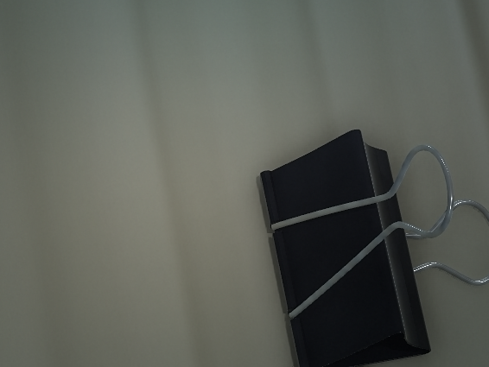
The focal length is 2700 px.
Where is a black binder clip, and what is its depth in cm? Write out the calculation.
Location: (344, 271)
Endpoints: (367, 144), (410, 356)
Apparent size = sqrt((410 - 367)^2 + (356 - 144)^2) = 216 px
Actual size: about 5.0 cm
Depth = focal length * actual size / apparent size = 2700 * 5.0 / 216 = 62.5 cm
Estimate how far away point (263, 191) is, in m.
0.63
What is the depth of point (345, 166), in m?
0.61
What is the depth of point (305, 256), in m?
0.61
